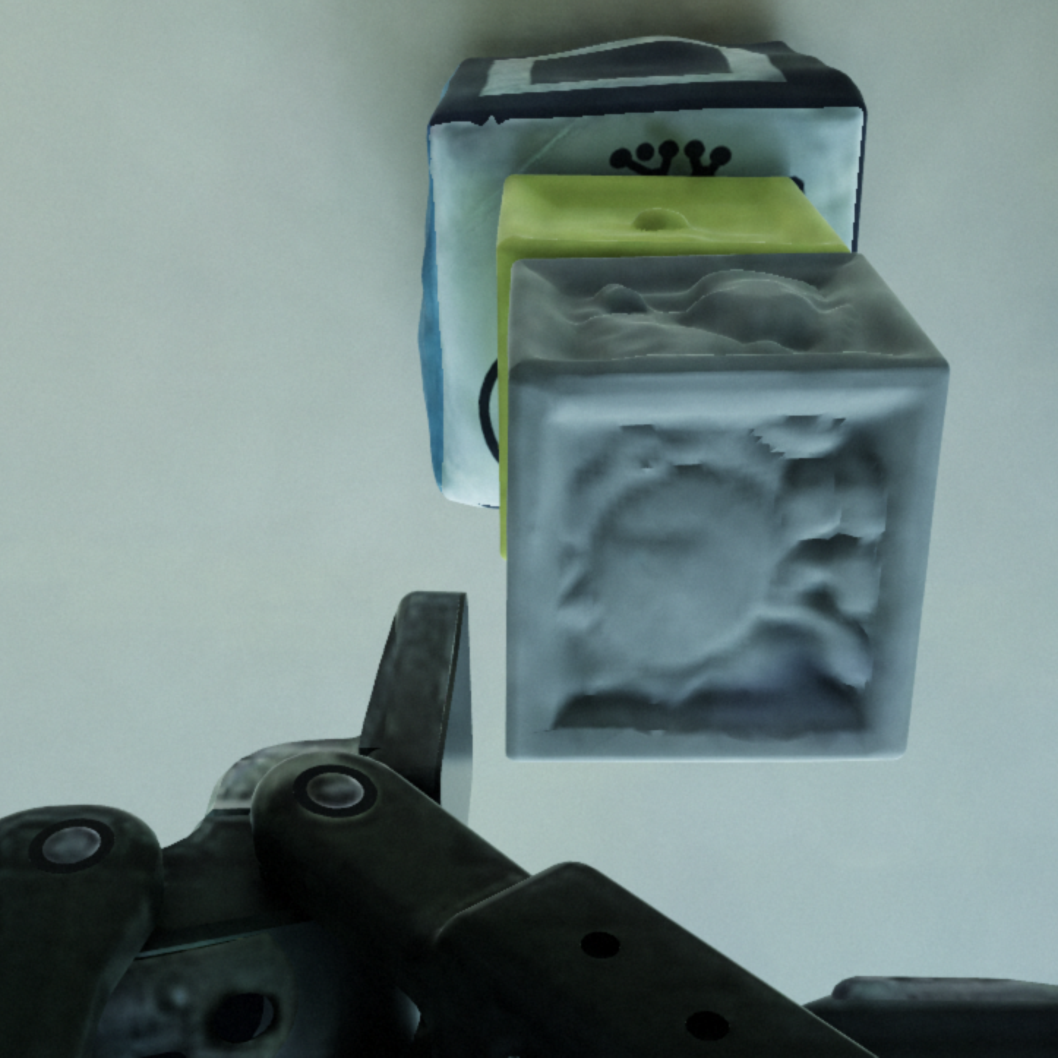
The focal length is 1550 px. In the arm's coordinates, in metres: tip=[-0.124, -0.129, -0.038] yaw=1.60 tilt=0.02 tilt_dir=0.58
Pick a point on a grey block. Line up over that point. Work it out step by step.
Grey block: pixel (798, 558)
Going straight down, the gripper lands at: (817, 530)
Gap right in the picture ≈ -0.002 m
Gap up in the picture ≈ -0.005 m
Picture right, in the arm's axes = (cos(yaw), sin(yaw)) = (cos(1.60), sin(1.60)) = (-0.029, 1.000)
Picture up, in the arm's axes = (-sin(yaw), cos(yaw)) = (-1.000, -0.029)
Move = gap right * picture right + gap up * picture up = -0.002 * (-0.029, 1.000) + (-0.005) * (-1.000, -0.029) = (0.005, -0.002) m
Goal = tip + move = (-0.124, -0.129) + (0.005, -0.002) = (-0.119, -0.131) m
Length of the move = sqrt(0.005^2 + (-0.002)^2) = 0.005 m
Lined up to begin with (within 0.02 m)? 0.005 < 0.02, so yes
